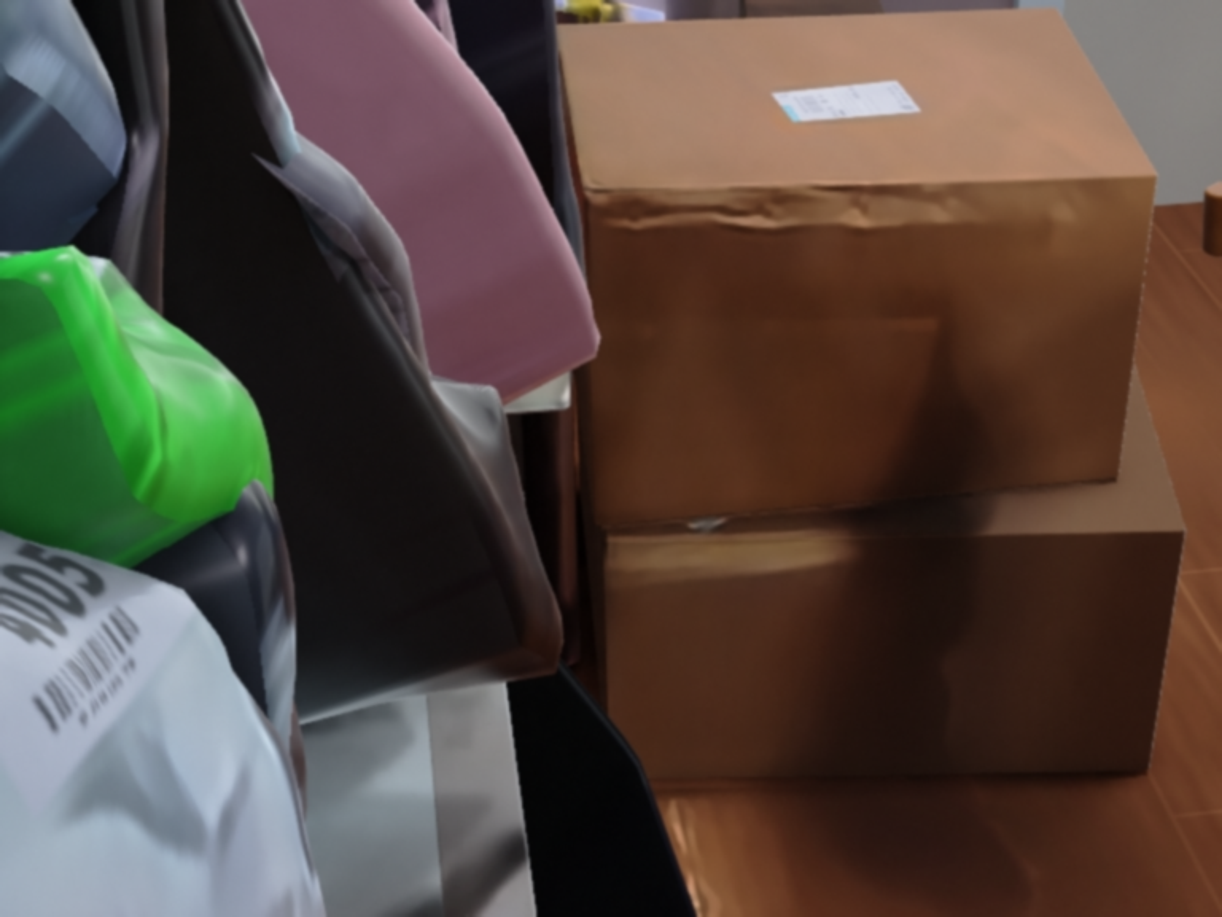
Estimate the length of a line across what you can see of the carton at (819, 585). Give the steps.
Actual size: about 56.7 cm
Endpoints: (590, 600), (1180, 563)
Apparent size = sqrt((1180 - 590)^2 + (600 - 563)^2) = 591 px
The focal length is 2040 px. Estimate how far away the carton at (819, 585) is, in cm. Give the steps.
Depth = focal length * actual size / apparent size = 2040 * 56.7 / 591 = 195.7 cm
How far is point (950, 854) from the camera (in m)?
1.996
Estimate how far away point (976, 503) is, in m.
1.976
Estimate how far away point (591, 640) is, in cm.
230.0
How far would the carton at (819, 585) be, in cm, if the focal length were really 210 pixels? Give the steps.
Depth = focal length * actual size / apparent size = 210 * 56.7 / 591 = 20.1 cm
